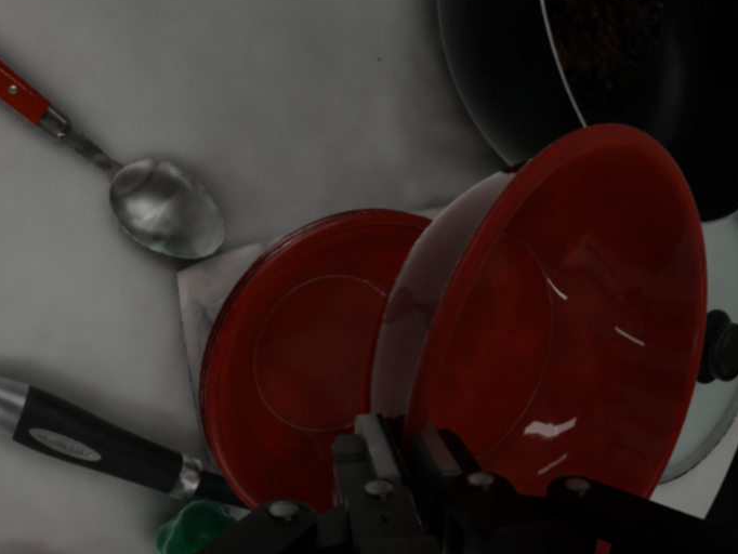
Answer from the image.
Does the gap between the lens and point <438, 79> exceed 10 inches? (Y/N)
Y.
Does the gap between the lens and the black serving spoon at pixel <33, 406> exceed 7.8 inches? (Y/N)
Y.
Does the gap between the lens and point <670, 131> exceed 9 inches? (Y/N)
Y.
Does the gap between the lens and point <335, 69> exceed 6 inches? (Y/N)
Y.
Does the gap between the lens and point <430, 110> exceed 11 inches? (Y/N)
Y.
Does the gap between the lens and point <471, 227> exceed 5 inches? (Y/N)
Y.
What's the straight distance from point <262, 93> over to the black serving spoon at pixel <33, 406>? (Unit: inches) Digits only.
7.7
